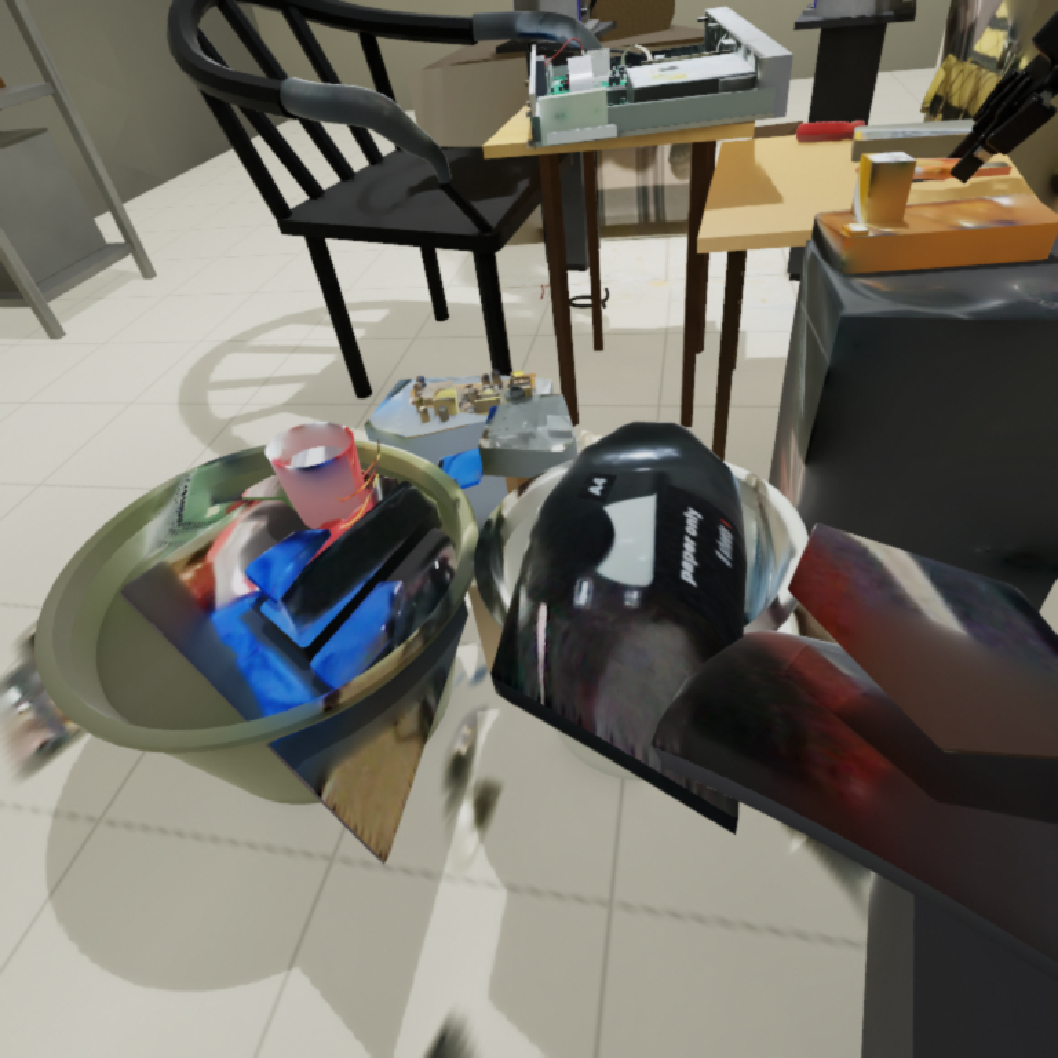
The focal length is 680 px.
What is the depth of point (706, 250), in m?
0.831
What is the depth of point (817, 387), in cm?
71.1
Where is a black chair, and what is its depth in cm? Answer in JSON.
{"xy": [475, 193], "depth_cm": 116.5}
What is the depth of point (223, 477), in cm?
87.4
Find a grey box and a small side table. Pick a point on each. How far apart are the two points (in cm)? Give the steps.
Grey box: pixel (537, 427), depth: about 79.7 cm
Small side table: pixel (788, 196), depth: about 89.5 cm
Offset across the image: about 45.9 cm
Depth offset = 89.5 - 79.7 = 9.8 cm
Total distance = sqrt(offset across the image^2 + depth offset^2) = sqrt(45.9^2 + 9.8^2) = 46.9 cm
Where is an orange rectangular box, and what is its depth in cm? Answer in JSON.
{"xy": [949, 229], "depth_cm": 66.9}
